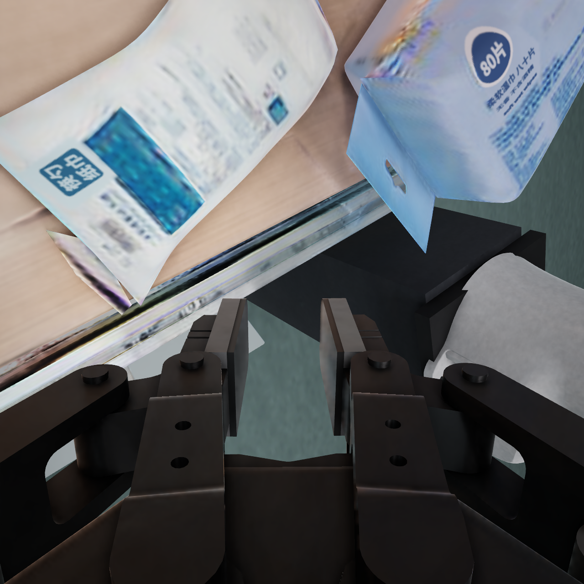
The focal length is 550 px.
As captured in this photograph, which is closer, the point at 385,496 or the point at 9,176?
the point at 385,496

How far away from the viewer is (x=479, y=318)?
0.467 metres

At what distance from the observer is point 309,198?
35.9cm

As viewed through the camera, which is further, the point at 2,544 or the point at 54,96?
the point at 54,96

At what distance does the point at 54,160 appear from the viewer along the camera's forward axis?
0.774ft

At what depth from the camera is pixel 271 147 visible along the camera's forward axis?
0.296 meters

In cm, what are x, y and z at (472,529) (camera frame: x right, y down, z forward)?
(2.4, 3.2, 7.3)

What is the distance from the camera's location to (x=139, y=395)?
0.365 ft

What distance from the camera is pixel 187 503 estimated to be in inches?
2.56

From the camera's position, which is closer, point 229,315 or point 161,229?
point 229,315

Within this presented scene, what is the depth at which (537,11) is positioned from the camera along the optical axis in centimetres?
28.5

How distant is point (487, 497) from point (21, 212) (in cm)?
23.7

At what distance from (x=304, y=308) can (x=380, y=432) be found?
0.585 meters

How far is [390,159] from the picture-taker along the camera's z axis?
1.079 feet

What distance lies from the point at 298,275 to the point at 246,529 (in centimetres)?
57.0

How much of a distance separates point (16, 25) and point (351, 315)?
0.662 ft

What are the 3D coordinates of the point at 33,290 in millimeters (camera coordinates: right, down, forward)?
(-128, -1, 272)
